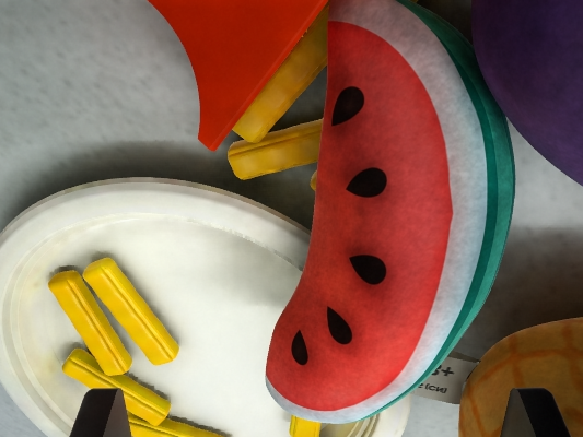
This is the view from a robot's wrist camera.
What is the depth value of the toy fry at pixel [83, 298]? 10.2 in
Camera-to-watermelon plushie at pixel [386, 197] range? 6.6 in
If you stretched a string from the toy fry at pixel [83, 298] straight to the watermelon plushie at pixel [386, 197], how long would it be? 5.8 in
am i right that pixel [21, 193] is further from camera than pixel [153, 77]
(yes/no) yes
Is pixel [94, 278] less than 22 in away from where the picture was taken? (yes/no) yes
